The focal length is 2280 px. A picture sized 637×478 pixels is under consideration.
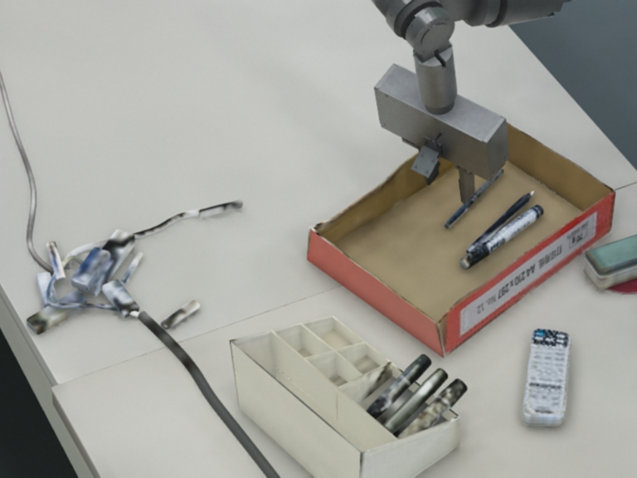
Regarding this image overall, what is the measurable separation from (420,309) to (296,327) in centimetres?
20.2

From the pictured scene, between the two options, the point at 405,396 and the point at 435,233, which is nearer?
the point at 405,396

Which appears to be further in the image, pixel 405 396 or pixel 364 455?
pixel 405 396

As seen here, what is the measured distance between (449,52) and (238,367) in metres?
0.443

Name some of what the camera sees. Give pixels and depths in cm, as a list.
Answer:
- dark marker (389, 392): 267.1 cm
- slim pen (493, 231): 294.3 cm
- mottled marker (434, 414): 264.1 cm
- thin dark pen (483, 190): 300.0 cm
- green eraser (614, 256): 288.4 cm
- white remote control (539, 406): 271.7 cm

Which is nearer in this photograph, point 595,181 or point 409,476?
point 409,476

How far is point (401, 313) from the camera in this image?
2804mm

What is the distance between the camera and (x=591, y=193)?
2.957 m

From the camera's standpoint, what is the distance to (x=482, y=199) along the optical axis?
118.00 inches

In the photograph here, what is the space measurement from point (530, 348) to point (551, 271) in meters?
0.154

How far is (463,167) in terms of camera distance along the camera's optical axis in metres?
2.800

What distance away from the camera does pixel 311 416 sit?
8.462 ft

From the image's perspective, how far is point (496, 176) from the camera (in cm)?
301.9

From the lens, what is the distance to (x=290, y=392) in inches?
101.98

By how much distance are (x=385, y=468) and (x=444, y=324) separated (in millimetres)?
243

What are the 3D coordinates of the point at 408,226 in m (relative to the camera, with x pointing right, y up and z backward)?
(0.117, 0.017, -2.957)

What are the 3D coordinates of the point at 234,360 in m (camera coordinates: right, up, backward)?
(-0.098, -0.142, -2.665)

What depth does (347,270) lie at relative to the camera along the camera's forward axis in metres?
2.844
